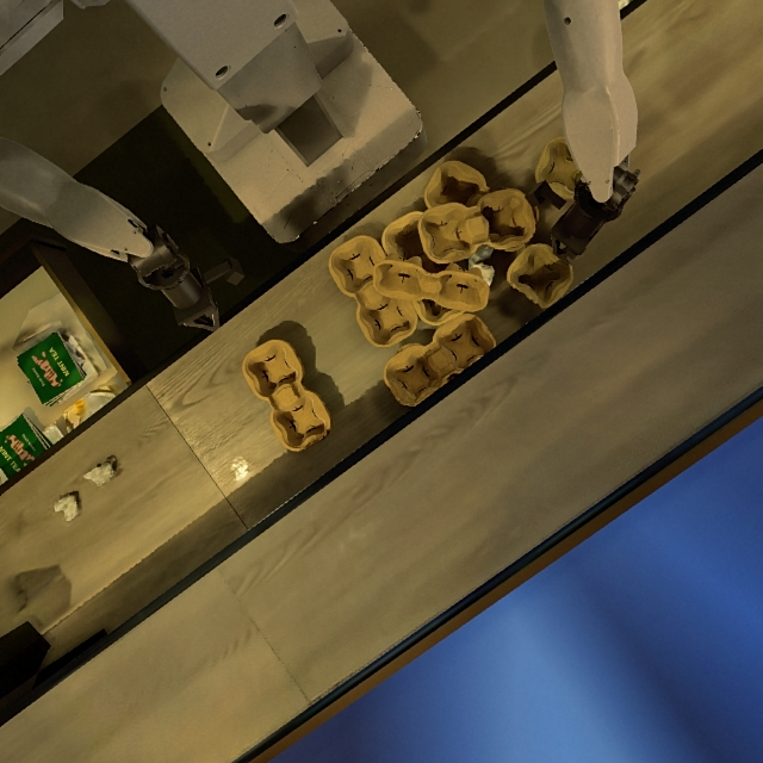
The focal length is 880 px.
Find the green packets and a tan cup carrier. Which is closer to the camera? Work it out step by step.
Green packets: at (45, 376), depth ≈ 194.5 cm
Tan cup carrier: at (445, 239), depth ≈ 166.3 cm
Depths: 166.3 < 194.5
Answer: tan cup carrier
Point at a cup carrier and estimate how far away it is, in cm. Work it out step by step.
Location: (390, 330)
Edges: (346, 242), (400, 341)
Size in the image = sqrt((400 - 346)^2 + (341 - 242)^2) = 113 px
True size ≈ 21.8 cm
Distance = focal length * true size / size in the image = 880 * 21.8 / 113 = 169.8 cm
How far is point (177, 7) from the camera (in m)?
1.139
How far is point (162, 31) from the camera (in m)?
1.163
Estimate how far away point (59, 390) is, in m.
1.942
